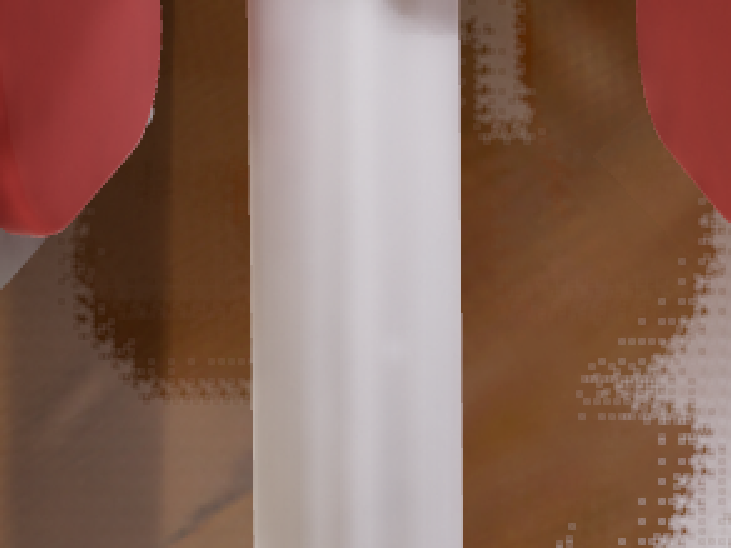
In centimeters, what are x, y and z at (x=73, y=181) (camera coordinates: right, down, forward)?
(-1.9, -0.6, 12.2)

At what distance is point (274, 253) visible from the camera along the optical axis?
13.5 cm

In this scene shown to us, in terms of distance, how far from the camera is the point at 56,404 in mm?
214

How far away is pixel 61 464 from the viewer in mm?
214

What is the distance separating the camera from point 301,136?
133 millimetres

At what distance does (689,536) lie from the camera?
214mm

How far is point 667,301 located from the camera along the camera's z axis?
0.211 m

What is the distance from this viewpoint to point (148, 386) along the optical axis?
0.699ft

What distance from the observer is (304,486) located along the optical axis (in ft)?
0.436

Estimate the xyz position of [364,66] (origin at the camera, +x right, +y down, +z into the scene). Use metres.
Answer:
(0.000, -0.015, 0.132)

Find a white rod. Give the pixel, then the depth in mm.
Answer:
[386, 479], 132 mm
